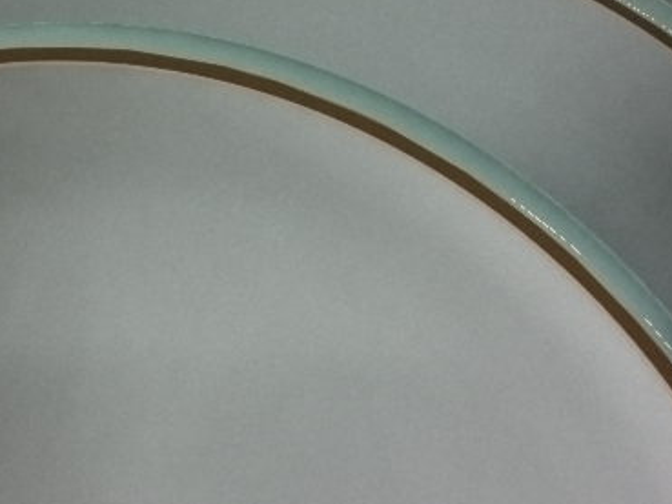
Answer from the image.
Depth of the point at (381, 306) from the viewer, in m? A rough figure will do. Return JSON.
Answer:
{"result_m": 0.13}
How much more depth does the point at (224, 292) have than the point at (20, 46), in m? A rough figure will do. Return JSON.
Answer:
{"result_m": 0.03}
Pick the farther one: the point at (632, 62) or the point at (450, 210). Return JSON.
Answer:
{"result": "point at (632, 62)"}
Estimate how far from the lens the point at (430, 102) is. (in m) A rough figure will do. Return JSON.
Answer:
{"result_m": 0.18}
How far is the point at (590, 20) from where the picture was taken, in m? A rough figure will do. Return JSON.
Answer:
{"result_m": 0.17}
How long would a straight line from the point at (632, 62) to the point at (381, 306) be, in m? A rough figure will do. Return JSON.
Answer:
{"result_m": 0.06}
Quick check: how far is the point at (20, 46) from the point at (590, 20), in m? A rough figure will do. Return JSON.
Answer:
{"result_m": 0.08}
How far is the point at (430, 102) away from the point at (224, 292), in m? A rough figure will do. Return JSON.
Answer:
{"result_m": 0.05}
